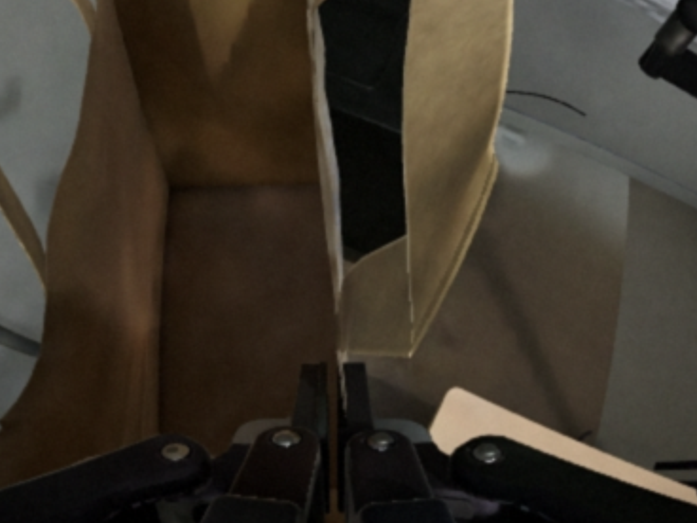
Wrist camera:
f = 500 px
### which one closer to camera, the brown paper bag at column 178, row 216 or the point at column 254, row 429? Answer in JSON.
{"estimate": "point at column 254, row 429"}

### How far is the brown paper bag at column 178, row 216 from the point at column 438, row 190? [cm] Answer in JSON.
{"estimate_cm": 45.2}

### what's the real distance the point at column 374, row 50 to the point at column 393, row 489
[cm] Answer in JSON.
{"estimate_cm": 109.0}

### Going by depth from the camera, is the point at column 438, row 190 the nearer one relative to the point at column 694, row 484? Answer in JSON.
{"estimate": true}

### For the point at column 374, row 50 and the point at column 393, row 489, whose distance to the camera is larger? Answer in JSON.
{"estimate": "point at column 374, row 50"}

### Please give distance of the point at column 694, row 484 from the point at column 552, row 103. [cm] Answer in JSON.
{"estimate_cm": 140.2}

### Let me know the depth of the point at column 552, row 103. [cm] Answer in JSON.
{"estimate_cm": 167.9}

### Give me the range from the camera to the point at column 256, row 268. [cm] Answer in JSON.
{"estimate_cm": 46.9}

